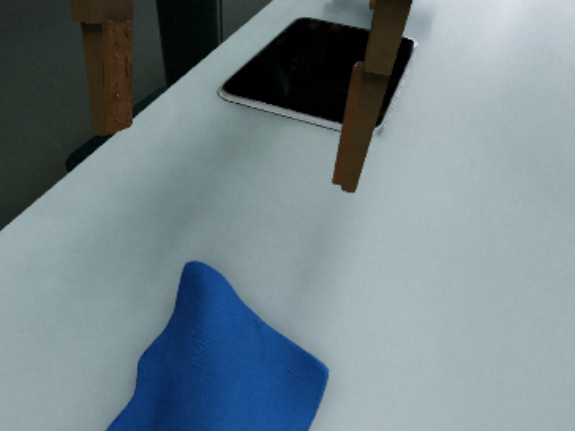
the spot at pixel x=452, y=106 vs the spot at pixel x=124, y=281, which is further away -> The spot at pixel x=452, y=106.
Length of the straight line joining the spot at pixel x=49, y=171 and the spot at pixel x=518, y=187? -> 56.8 inches.
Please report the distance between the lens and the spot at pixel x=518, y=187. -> 13.8 inches.
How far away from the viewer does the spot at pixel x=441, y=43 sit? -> 21.5 inches.
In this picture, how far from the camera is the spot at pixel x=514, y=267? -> 11.6 inches.
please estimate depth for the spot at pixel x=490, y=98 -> 17.7 inches.
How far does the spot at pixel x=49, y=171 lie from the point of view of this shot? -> 56.3 inches.
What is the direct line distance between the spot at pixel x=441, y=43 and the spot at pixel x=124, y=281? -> 18.9 inches.
